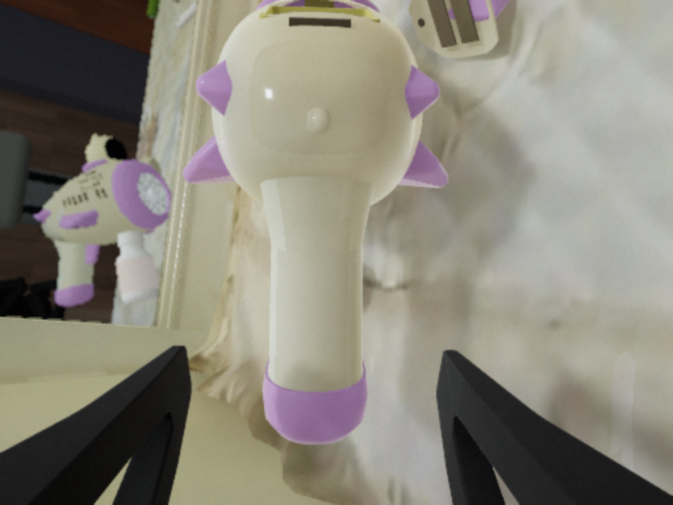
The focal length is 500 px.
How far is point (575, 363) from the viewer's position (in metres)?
0.159

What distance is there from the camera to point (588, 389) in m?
0.153

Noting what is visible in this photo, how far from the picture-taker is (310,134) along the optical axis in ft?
0.401

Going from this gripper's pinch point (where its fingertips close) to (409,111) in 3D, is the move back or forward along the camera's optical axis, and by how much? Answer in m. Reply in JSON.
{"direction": "forward", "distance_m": 0.020}

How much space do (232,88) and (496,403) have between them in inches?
3.88

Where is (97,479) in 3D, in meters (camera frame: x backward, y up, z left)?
(-0.072, -0.033, 0.034)

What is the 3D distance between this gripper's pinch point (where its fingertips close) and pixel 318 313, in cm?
2.5

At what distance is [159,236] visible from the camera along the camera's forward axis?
14.68 inches

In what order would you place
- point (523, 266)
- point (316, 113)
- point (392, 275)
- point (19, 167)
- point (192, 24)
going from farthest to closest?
point (192, 24) → point (19, 167) → point (392, 275) → point (523, 266) → point (316, 113)

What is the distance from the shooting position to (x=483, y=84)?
20.8 cm

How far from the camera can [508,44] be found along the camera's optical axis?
7.87 inches

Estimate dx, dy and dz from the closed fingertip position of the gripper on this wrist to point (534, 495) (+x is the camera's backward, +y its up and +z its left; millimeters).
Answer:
(48, -6, -32)

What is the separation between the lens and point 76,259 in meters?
0.341

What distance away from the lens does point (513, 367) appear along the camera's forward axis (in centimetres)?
17.6

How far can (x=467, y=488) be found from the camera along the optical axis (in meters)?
0.098

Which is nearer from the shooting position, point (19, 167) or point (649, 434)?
point (649, 434)

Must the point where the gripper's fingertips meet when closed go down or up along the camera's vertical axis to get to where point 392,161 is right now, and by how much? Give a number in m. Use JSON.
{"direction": "up", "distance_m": 0.052}

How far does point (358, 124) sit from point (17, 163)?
290 mm

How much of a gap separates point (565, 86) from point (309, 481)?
19.4 centimetres

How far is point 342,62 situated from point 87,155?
0.283 m

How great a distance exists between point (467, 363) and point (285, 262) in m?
0.061

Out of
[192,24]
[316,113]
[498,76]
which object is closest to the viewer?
[316,113]

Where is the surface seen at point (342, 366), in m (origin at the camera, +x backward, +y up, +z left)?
(-0.140, -0.032, -0.002)

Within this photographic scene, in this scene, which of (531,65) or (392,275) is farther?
(392,275)

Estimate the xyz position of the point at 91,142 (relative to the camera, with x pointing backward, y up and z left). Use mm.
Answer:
(-347, 76, 170)

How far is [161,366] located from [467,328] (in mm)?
129
